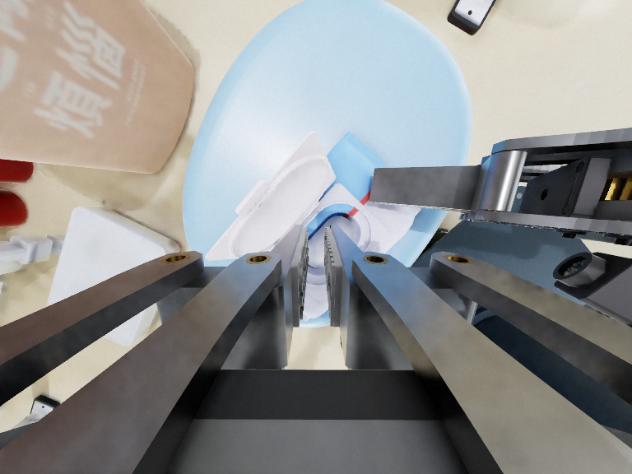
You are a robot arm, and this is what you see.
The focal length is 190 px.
Operator: How much more depth does the spot at pixel (212, 187) have than the spot at pixel (304, 219)? (in centimeters)
Robot: That's about 4.1 centimeters.
Operator: What distance separates the spot at pixel (199, 212) from the camera? (in centimeters)
Robot: Maybe 18.9 centimeters.
Operator: Give me the range from the camera to the spot at pixel (490, 173). (in centimeters)
Robot: Looks like 8.0 centimeters.
Operator: If I drew a straight line from the spot at pixel (304, 219) to the spot at pixel (199, 212), how long would it be? (in centimeters)
Robot: About 11.9 centimeters.
Operator: Guess how far the spot at pixel (136, 30) is from the lens. (in centimeters)
Robot: 37.9 centimeters.
Operator: Is the spot at pixel (520, 195) in excess of 22 centimeters from the lens?
Robot: yes
